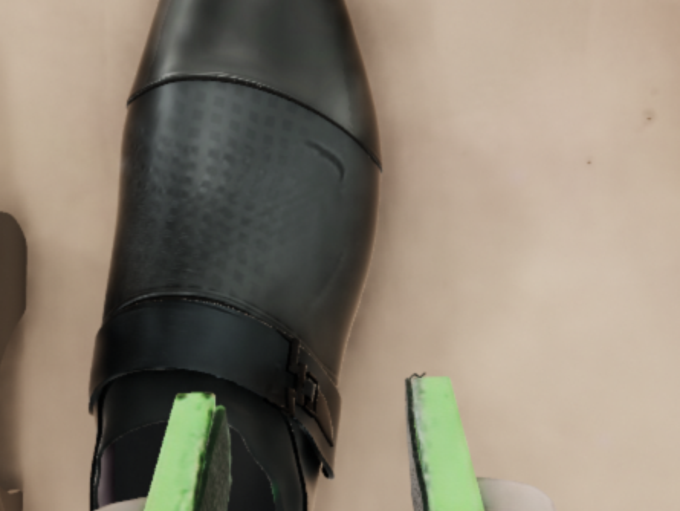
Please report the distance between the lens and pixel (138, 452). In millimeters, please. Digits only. 279
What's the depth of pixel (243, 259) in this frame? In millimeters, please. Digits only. 248
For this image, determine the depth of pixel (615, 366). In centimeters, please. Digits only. 32.6
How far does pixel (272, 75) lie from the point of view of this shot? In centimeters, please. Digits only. 26.1
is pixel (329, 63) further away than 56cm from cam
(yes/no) No
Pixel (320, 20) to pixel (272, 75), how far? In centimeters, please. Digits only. 2.4
